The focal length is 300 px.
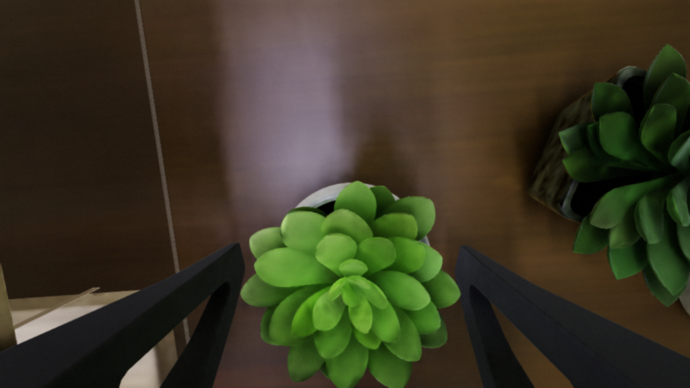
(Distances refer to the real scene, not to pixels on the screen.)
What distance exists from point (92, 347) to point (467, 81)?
0.155 metres

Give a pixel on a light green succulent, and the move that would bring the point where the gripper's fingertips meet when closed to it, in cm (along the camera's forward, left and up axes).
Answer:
[368,289], offset (-2.8, -0.5, -0.4)

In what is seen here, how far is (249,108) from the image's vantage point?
0.142 meters

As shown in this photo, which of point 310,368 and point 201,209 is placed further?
point 201,209

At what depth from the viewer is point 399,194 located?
14.5cm

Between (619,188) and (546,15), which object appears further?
(546,15)

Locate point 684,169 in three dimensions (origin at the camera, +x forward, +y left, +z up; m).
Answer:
(0.093, -0.106, 0.008)

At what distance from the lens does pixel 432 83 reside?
139mm

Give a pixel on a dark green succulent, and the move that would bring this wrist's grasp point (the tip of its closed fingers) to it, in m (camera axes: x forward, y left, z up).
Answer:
[614, 194], offset (-0.027, -0.080, 0.024)

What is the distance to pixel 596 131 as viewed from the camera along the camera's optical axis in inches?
3.69

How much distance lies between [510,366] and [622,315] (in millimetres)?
105

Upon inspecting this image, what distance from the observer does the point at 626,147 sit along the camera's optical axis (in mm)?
96

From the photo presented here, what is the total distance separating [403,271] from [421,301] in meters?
0.011

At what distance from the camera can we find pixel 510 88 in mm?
138

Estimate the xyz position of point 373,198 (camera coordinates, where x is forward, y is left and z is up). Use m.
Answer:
(0.095, -0.009, -0.001)

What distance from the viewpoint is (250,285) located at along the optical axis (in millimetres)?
94

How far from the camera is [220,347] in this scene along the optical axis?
10.1 cm

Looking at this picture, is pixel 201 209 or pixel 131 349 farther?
pixel 201 209

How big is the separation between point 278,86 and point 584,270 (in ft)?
0.566
